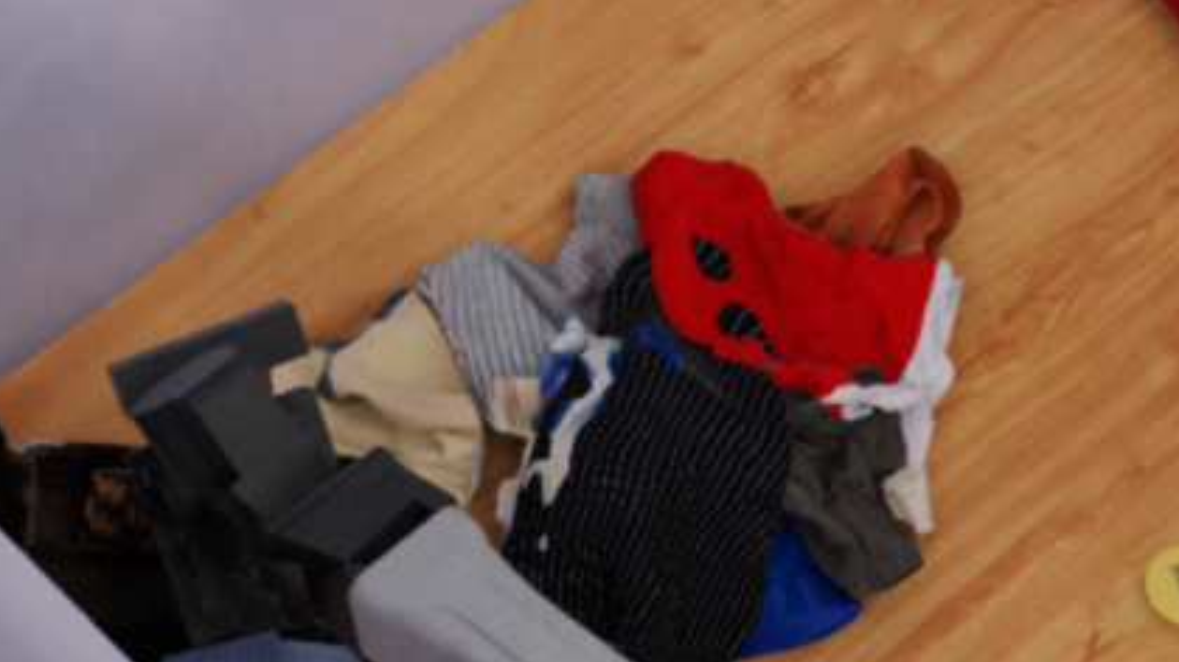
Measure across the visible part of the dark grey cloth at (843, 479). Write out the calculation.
True span ≈ 9.8 cm
Opposite edges: (834, 415), (861, 597)
Apparent span = √((861 − 834)² + (597 − 415)²) = 184 px
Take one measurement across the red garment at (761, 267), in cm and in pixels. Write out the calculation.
True span ≈ 20.0 cm
Opposite edges: (629, 192), (951, 376)
Apparent span = √((951 − 629)² + (376 − 192)²) = 371 px
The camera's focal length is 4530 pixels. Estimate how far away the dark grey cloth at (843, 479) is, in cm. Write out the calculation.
Depth = focal length × true span / apparent span = 4530 × 9.8 / 184 = 241.3 cm
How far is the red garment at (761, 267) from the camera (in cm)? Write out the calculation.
Depth = focal length × true span / apparent span = 4530 × 20.0 / 371 = 244.2 cm
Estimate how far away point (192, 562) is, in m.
2.147
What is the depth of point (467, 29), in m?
2.533
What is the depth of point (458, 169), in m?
2.481
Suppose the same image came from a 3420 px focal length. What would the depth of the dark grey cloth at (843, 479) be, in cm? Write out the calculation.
Depth = focal length × true span / apparent span = 3420 × 9.8 / 184 = 182.2 cm
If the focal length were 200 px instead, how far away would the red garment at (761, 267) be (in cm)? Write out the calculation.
Depth = focal length × true span / apparent span = 200 × 20.0 / 371 = 10.8 cm
